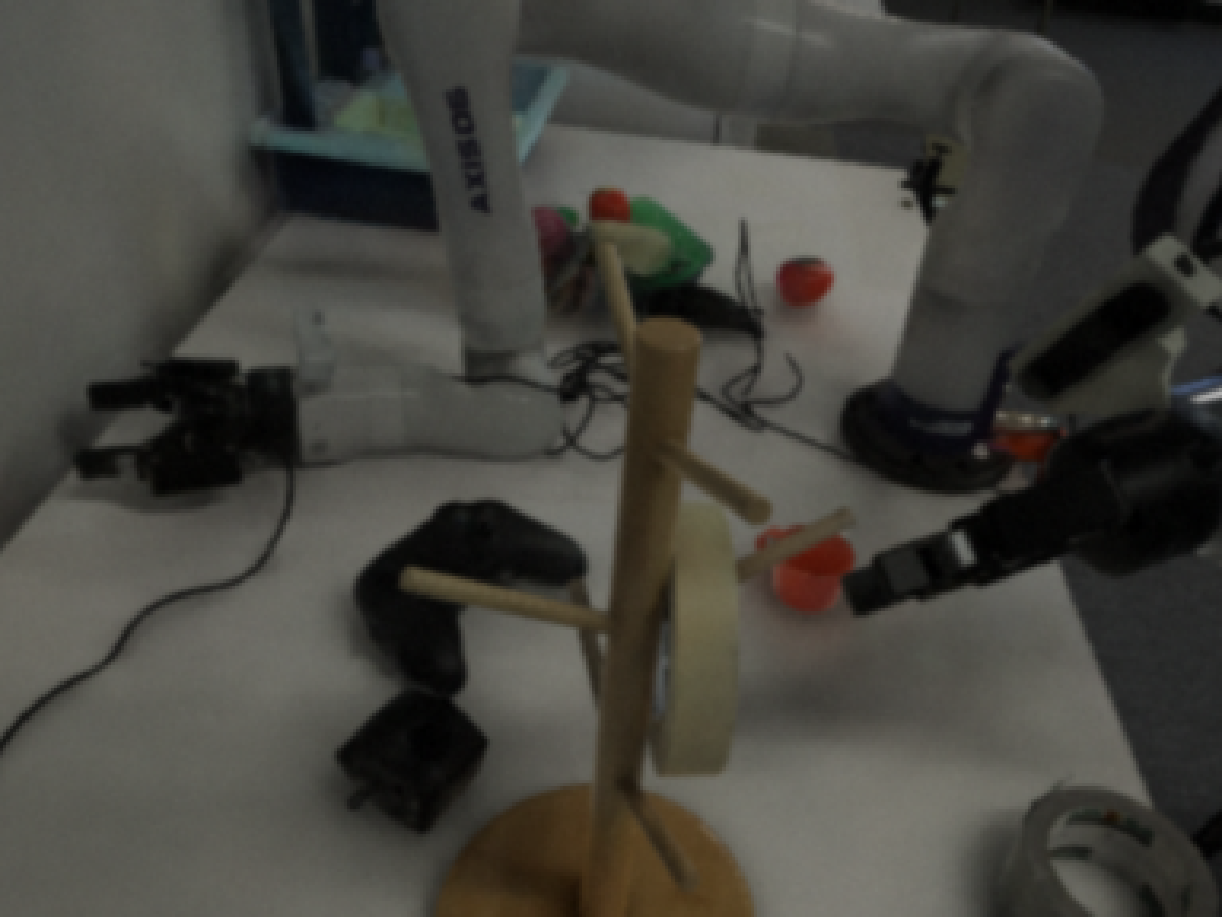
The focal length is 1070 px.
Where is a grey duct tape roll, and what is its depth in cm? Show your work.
Location: (1159, 848)
Opposite edges: (1015, 845), (1195, 845)
Span in the image = 1195 - 1015 = 180 px
True span ≈ 10.2 cm
Depth = focal length · true span / span in the image = 1070 · 10.2 / 180 = 60.6 cm
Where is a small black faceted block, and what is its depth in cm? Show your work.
Location: (399, 756)
Opposite edges: (369, 805), (464, 710)
Span in the image = √((464 - 369)² + (805 - 710)²) = 134 px
True span ≈ 7.1 cm
Depth = focal length · true span / span in the image = 1070 · 7.1 / 134 = 56.7 cm
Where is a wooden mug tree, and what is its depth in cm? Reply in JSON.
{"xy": [603, 858], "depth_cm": 50.5}
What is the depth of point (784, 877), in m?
0.593
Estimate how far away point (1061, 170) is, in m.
0.781
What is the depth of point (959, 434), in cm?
92.1
